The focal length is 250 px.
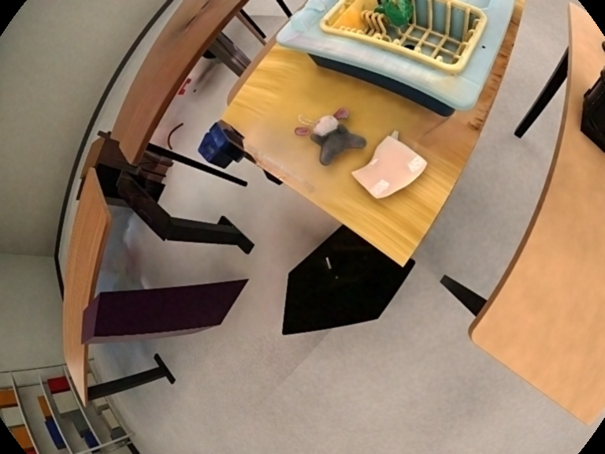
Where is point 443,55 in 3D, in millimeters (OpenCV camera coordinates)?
(183, -222, 227)

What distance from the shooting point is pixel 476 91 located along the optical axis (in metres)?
0.17

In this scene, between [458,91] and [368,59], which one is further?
[368,59]

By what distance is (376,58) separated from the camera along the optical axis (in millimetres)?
210

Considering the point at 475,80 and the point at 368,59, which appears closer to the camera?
the point at 475,80

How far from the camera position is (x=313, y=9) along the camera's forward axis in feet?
0.77

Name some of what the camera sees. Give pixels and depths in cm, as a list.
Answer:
- blue sink (358, 55): 21.9 cm
- gray plush mouse (329, 136): 28.8 cm
- blue clamp (228, 147): 29.7 cm
- yellow dish rack (353, 18): 23.5 cm

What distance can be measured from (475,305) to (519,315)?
0.551 ft

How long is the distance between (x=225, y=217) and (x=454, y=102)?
4.004 feet

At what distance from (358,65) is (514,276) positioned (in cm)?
31.5

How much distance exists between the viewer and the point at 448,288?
0.64 m

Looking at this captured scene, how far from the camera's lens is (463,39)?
0.20 m

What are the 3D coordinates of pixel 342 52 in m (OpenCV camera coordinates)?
(0.045, -0.197, 0.227)

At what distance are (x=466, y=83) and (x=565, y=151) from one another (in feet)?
0.72

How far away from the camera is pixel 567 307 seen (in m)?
0.18

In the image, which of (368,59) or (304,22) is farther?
(304,22)

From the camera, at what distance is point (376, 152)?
270 mm

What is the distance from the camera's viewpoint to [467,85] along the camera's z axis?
0.556ft
